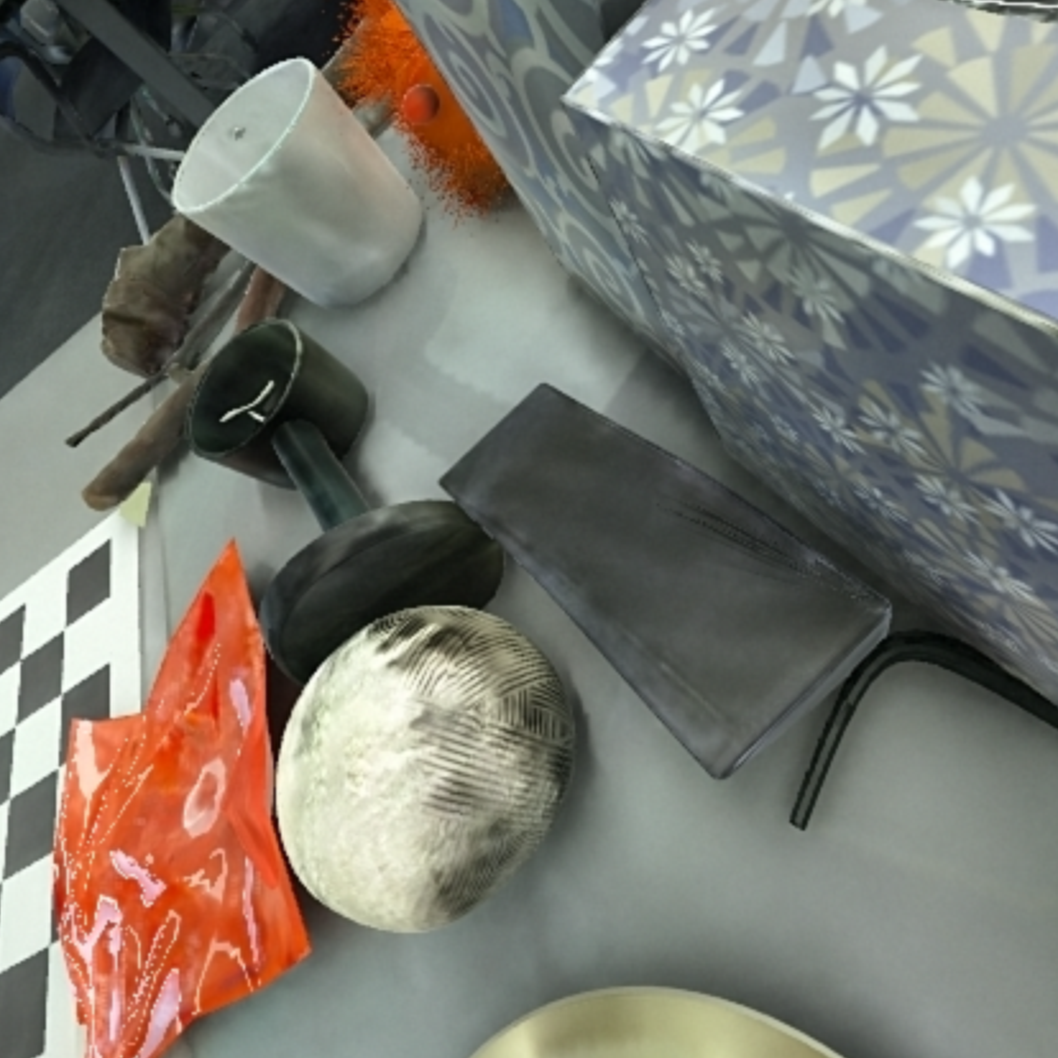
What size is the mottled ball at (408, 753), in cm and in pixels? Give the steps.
True size ≈ 7.5 cm
Edges: (322, 667), (523, 868)
Size in the image = √((523 - 322)² + (868 - 667)²) = 284 px
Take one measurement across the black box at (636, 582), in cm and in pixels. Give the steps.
True size ≈ 5.2 cm
Edges: (585, 634), (730, 489)
Size in the image = √((730 - 585)² + (634 - 489)²) = 205 px
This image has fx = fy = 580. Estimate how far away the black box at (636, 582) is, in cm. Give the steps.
Distance from the camera = focal length · true size / size in the image = 580 · 5.2 / 205 = 14.7 cm
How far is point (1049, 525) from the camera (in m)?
0.073
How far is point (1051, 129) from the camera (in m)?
0.054
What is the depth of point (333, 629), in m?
0.175
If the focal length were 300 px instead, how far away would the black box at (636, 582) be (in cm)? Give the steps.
Distance from the camera = focal length · true size / size in the image = 300 · 5.2 / 205 = 7.6 cm
